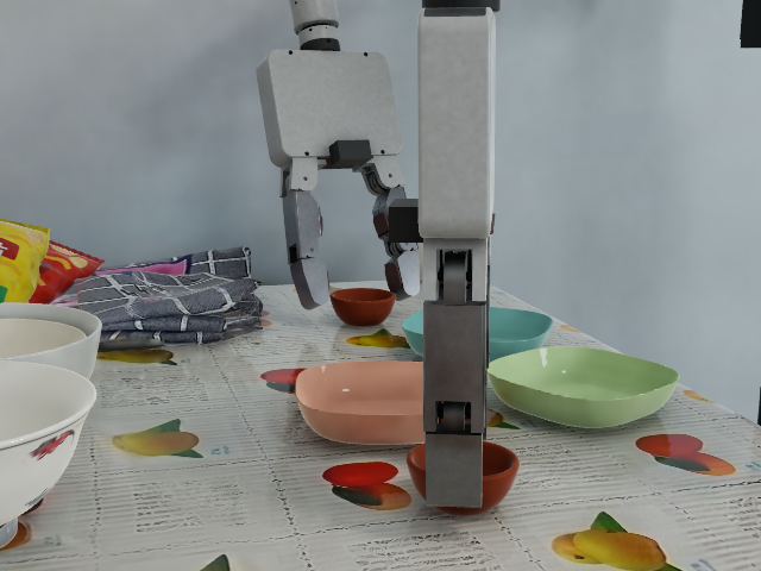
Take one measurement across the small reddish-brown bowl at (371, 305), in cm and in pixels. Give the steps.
Physical span ≈ 6.5 cm
Opposite edges: (332, 307), (392, 307)
Span in pixels = 392 - 332 = 60 px
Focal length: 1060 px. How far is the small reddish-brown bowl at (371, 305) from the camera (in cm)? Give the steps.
Depth = focal length * physical span / span in pixels = 1060 * 6.5 / 60 = 114.8 cm
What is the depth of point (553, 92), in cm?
159.9
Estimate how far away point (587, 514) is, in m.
0.691
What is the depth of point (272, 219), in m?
1.517
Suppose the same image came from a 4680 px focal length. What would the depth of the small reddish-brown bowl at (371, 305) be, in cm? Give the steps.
Depth = focal length * physical span / span in pixels = 4680 * 6.5 / 60 = 507.0 cm
